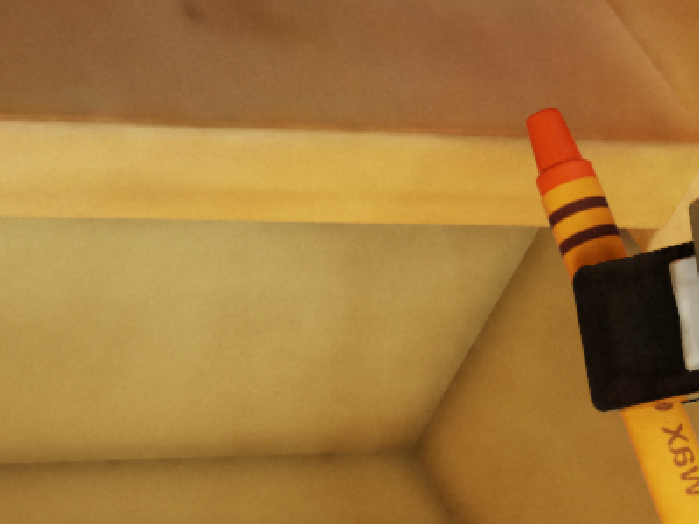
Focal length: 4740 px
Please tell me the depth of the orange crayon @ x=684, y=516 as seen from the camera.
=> Around 67.7 cm.
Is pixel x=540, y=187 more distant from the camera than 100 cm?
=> no
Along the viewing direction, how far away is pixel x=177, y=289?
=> It's 76.0 cm away.
